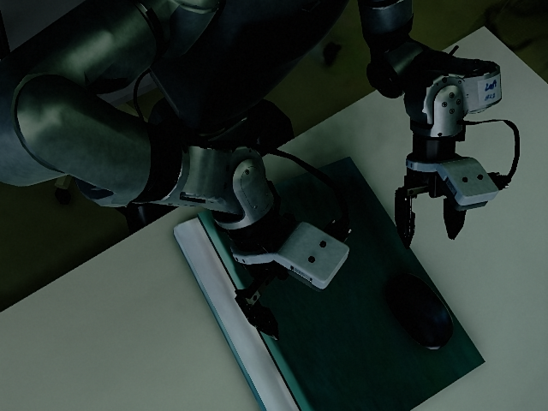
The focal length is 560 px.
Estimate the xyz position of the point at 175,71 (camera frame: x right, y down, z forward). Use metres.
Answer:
(-0.111, -0.150, 0.625)

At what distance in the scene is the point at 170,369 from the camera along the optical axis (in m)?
0.654

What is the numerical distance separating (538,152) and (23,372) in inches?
33.59

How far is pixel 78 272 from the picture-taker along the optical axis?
0.683 m

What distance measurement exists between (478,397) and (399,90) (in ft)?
1.363

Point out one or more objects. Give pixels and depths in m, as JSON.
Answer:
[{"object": "black rounded oval block", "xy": [413, 317], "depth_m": 0.703}]

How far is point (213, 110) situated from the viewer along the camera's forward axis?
2.215 ft

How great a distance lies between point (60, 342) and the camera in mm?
640

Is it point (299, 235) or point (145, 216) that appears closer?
point (299, 235)

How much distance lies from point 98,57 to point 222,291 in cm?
38.5

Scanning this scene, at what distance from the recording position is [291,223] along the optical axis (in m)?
0.538

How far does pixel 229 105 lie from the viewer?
68.4cm

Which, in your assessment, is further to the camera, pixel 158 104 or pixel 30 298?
pixel 158 104

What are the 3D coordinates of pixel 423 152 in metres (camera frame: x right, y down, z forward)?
(0.173, -0.061, 0.646)

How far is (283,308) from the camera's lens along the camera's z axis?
27.48 inches

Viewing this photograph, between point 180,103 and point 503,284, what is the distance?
529 mm

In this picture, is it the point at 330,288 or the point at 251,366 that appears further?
the point at 330,288

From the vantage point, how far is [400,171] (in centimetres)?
87.2
